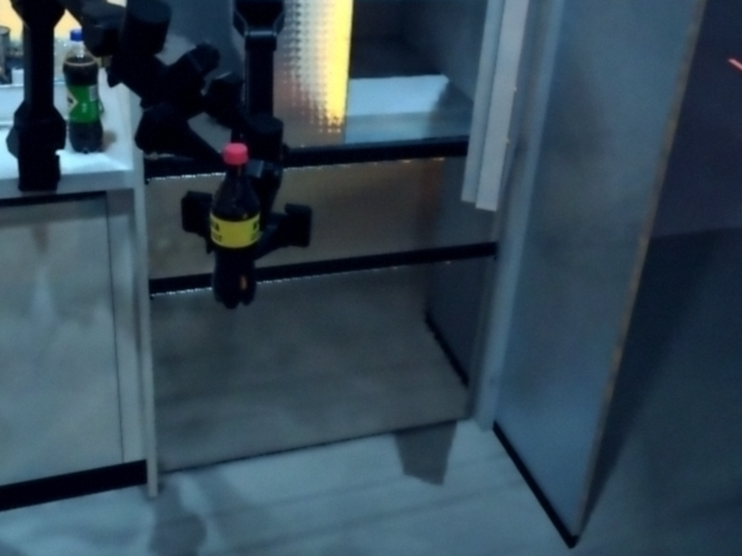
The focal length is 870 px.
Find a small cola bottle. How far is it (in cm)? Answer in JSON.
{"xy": [235, 280], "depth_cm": 119.7}
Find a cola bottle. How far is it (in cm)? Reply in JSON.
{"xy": [89, 128], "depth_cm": 165.8}
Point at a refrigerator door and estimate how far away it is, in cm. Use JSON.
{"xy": [507, 38], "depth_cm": 147.8}
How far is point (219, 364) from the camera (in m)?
1.977
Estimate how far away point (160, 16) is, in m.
1.104
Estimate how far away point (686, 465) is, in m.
2.224
